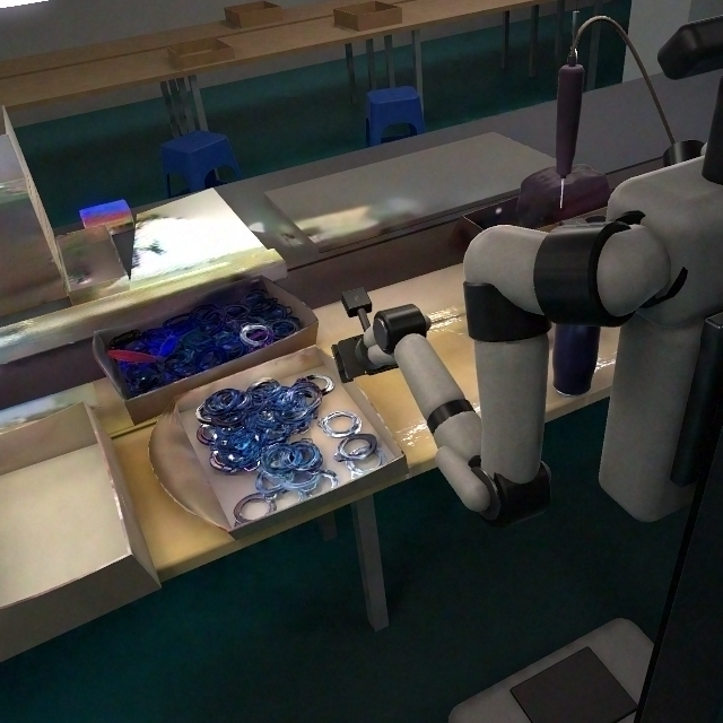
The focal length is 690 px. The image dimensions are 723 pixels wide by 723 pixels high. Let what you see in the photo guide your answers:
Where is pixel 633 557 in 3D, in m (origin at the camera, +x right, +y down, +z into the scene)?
(0.733, 0.529, 1.865)

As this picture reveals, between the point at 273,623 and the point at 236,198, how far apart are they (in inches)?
51.10

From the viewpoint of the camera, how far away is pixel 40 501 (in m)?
1.200

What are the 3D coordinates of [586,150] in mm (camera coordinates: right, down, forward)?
(743, -694, 2279)

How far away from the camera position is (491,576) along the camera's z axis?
6.099ft

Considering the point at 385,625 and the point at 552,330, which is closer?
the point at 552,330

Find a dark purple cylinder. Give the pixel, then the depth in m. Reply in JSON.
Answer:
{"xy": [569, 112], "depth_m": 1.198}

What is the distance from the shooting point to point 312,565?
194.5cm

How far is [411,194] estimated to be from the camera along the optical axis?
2075mm

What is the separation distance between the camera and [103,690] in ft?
5.582

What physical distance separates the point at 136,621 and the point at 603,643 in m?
1.186

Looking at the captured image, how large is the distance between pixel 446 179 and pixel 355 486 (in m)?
1.313

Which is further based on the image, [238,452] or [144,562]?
[238,452]

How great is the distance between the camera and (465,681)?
1.632 m

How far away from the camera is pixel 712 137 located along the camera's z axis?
2.073ft

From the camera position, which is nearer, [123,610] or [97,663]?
[97,663]

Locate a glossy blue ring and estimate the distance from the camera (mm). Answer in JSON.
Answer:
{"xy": [260, 434], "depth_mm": 1252}

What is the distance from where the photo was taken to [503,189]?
2.044 meters

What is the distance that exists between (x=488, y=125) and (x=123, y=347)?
5.590 feet
